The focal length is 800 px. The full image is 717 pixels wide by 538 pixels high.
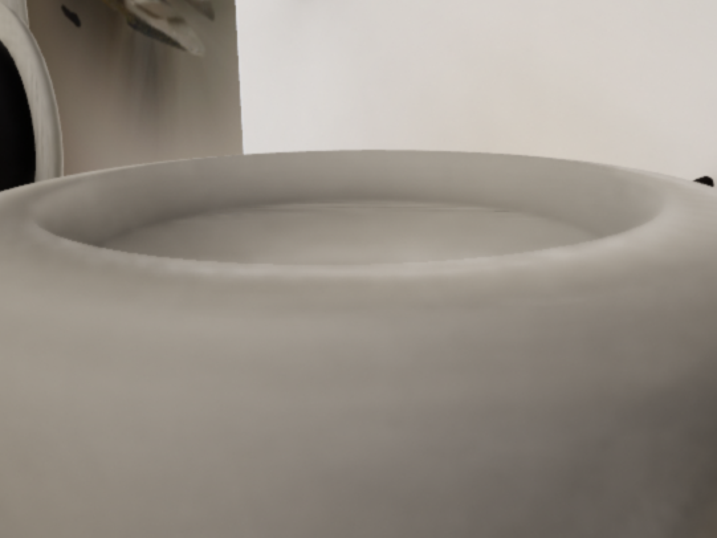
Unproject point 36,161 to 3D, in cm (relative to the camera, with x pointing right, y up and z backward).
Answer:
(-10.4, 3.5, -26.0)

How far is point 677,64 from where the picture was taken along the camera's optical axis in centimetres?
23.9

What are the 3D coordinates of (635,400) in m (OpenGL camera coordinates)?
(0.016, -0.008, -0.045)

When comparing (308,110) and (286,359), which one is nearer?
(286,359)

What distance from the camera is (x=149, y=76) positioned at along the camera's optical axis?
1909 millimetres

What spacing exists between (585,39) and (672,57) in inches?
1.23

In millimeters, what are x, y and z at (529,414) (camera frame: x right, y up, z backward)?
(9, -8, -43)

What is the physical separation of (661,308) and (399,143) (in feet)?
0.951

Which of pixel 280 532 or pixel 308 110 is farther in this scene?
pixel 308 110

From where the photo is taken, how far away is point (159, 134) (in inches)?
75.80

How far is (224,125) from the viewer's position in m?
1.713

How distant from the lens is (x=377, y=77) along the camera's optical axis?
13.16 inches

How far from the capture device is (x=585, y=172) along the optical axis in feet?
0.293

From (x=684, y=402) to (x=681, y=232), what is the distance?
1.7cm

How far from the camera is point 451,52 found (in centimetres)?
30.3

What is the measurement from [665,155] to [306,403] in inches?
9.11

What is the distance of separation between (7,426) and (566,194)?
0.065 metres

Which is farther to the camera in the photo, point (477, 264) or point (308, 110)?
point (308, 110)

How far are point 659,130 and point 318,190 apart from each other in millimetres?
177

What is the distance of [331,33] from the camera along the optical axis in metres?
0.350

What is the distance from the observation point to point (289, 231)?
8.7 cm
